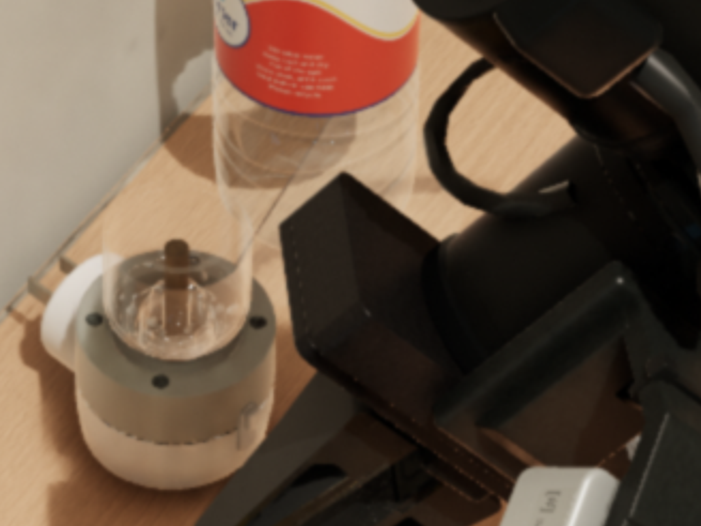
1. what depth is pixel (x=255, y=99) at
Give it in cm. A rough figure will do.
96 cm
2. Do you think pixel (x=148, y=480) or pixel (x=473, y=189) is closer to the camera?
pixel (x=473, y=189)
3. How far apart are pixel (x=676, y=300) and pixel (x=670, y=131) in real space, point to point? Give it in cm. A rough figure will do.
5 cm
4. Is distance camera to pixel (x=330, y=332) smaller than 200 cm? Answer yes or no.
yes
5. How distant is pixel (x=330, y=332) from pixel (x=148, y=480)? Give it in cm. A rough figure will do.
26 cm
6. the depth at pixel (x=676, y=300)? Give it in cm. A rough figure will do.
69 cm
